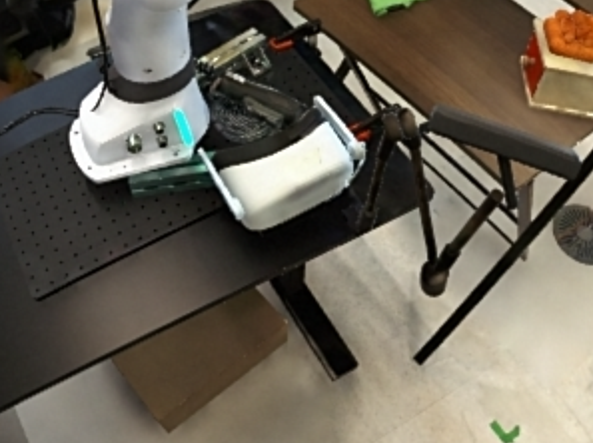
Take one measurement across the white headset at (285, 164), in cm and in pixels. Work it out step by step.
Real size: about 19.6 cm
Endpoints: (221, 194), (351, 134)
Apparent size = sqrt((351 - 221)^2 + (194 - 134)^2) = 143 px
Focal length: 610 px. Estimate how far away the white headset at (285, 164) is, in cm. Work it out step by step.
Depth = focal length * real size / apparent size = 610 * 19.6 / 143 = 83.6 cm
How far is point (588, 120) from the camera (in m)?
1.112
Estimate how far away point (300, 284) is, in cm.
161.5
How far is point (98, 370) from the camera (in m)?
1.525
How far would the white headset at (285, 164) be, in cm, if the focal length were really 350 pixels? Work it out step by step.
Depth = focal length * real size / apparent size = 350 * 19.6 / 143 = 48.0 cm
